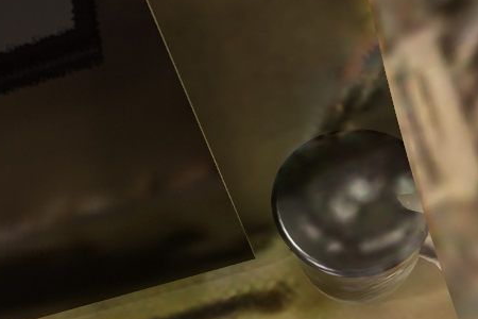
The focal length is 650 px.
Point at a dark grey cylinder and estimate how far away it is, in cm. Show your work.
Location: (345, 218)
Opposite edges: (281, 237), (400, 203)
Apparent size = √((400 - 281)² + (237 - 203)²) = 124 px
Real size ≈ 3.2 cm
Depth = focal length × real size / apparent size = 650 × 3.2 / 124 = 16.8 cm
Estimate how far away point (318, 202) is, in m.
0.174
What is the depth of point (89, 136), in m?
0.128
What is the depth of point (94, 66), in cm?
11.0
